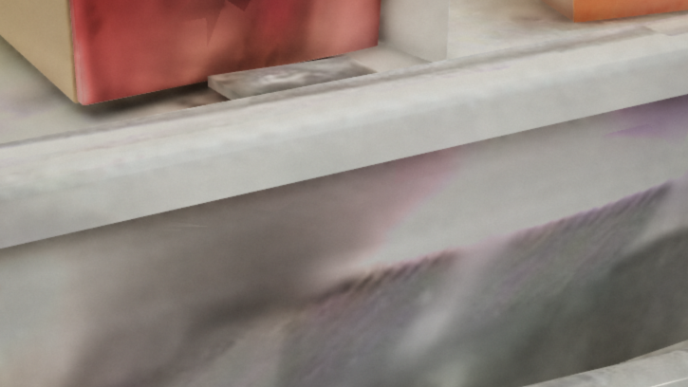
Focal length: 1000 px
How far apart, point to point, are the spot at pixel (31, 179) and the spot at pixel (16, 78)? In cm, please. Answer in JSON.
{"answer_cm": 10.8}
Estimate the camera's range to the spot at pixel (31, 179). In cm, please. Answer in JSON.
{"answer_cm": 26.6}
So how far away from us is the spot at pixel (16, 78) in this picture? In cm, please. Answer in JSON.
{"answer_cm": 36.1}
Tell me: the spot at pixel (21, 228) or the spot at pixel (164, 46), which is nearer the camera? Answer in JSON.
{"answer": "spot at pixel (21, 228)"}
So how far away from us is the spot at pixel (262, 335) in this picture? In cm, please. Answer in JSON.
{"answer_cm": 35.5}
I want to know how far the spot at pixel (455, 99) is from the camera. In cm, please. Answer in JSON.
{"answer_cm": 31.5}
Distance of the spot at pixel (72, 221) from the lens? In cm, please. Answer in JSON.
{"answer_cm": 27.5}
